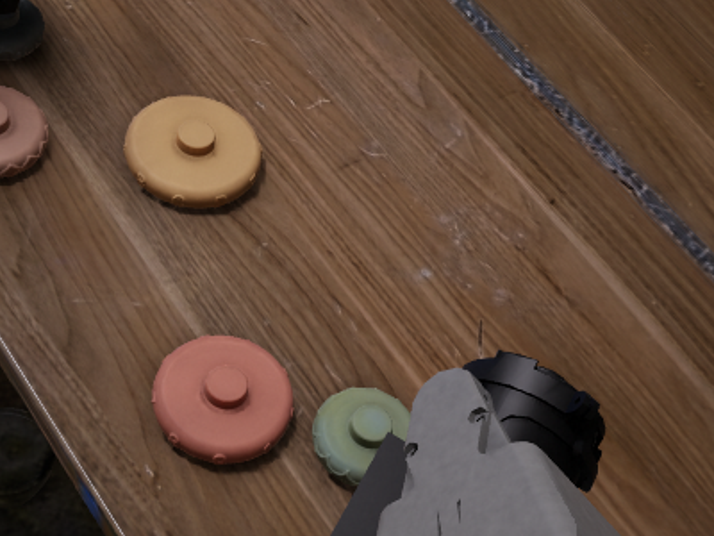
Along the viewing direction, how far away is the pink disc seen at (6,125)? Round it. About 34 inches.
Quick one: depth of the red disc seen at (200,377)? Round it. About 31 inches.
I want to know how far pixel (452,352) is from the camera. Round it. About 34 inches.
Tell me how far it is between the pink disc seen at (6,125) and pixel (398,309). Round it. About 11 inches.
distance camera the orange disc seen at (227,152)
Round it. About 35 inches.
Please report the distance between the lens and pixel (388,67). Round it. About 40 inches.
